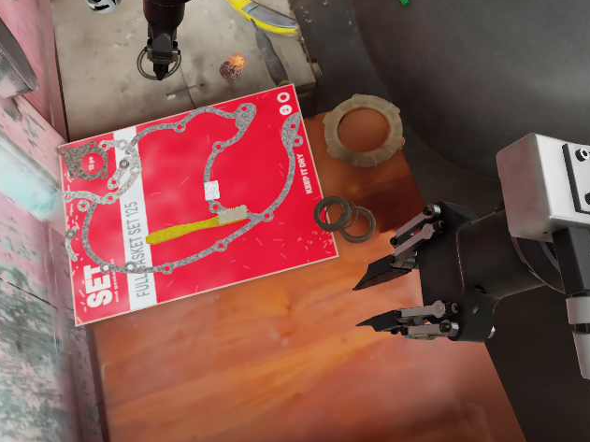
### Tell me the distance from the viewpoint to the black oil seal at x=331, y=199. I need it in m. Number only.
0.631

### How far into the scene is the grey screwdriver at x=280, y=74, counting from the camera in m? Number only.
0.787

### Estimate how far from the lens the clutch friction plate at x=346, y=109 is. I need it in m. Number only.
0.684

